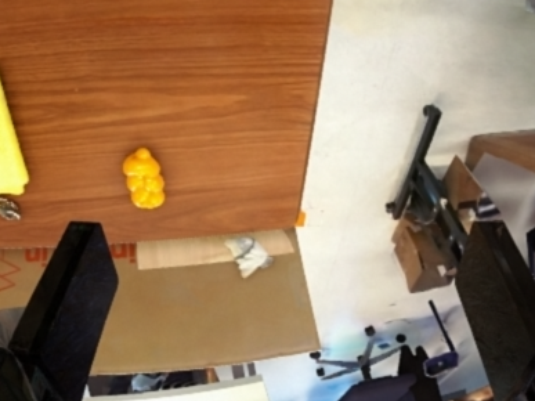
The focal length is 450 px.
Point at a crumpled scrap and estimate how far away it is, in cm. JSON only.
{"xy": [249, 250], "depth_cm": 58.1}
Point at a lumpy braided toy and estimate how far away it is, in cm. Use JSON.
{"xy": [144, 166], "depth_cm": 44.7}
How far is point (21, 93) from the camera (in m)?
0.386
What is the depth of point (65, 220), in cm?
50.2
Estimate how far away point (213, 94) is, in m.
0.438
